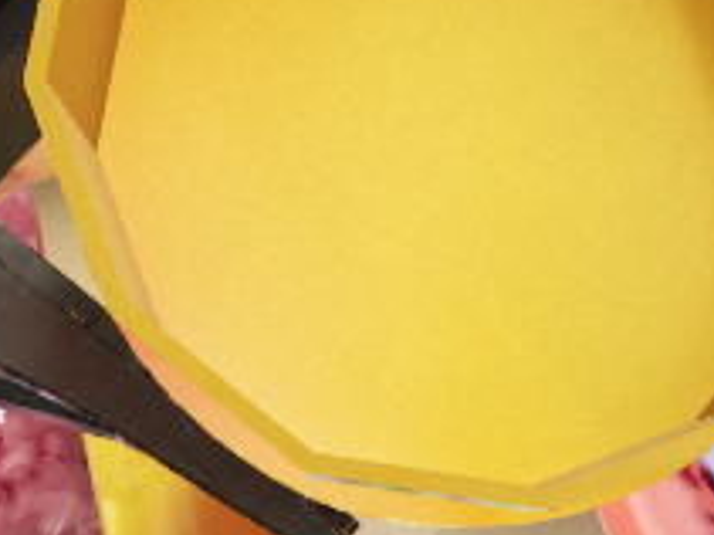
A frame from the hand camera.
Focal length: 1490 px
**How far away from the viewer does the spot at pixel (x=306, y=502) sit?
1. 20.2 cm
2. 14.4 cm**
2

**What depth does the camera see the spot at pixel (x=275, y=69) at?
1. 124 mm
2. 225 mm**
1

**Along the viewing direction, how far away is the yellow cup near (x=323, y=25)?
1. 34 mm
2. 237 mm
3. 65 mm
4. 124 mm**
4

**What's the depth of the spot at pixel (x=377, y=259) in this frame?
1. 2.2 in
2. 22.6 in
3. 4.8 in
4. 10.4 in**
3

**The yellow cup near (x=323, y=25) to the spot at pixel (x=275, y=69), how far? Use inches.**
0.2 in

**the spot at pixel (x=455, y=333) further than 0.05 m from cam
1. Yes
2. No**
1

